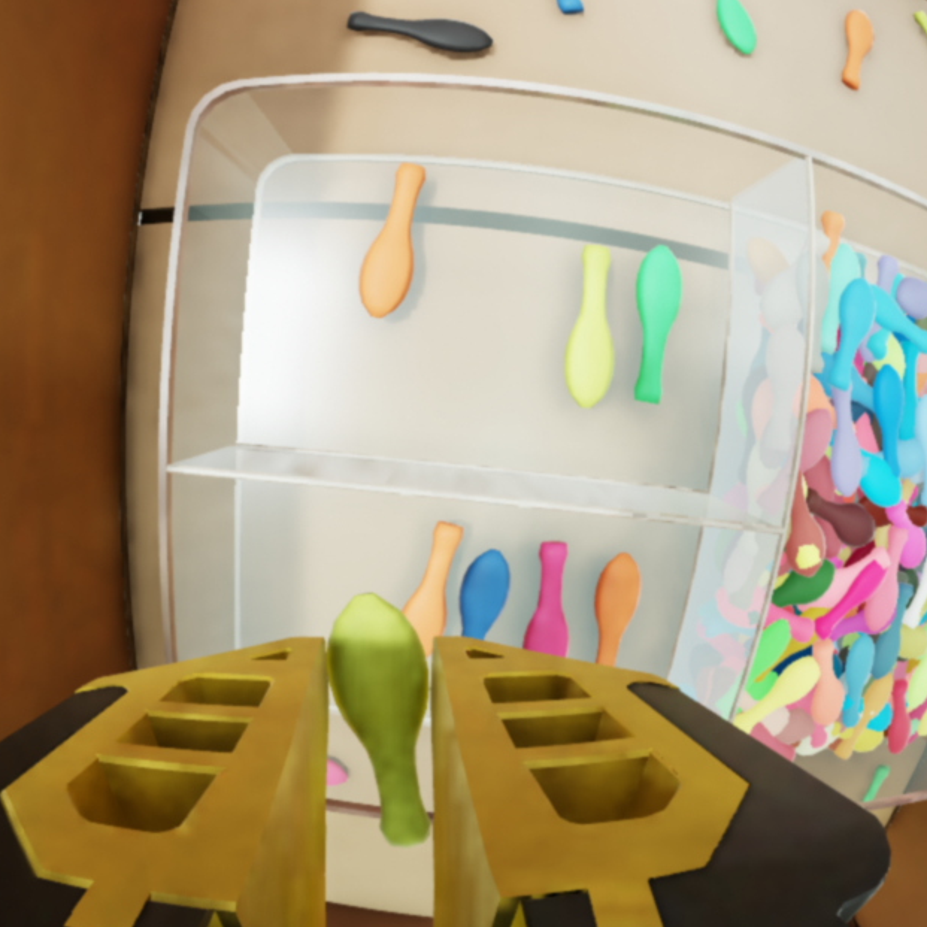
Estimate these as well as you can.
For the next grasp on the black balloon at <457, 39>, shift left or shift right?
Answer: Right
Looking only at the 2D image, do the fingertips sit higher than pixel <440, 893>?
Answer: Yes
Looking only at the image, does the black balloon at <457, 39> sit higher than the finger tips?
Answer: Yes
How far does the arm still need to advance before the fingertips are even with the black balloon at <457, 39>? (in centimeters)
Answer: 12 cm
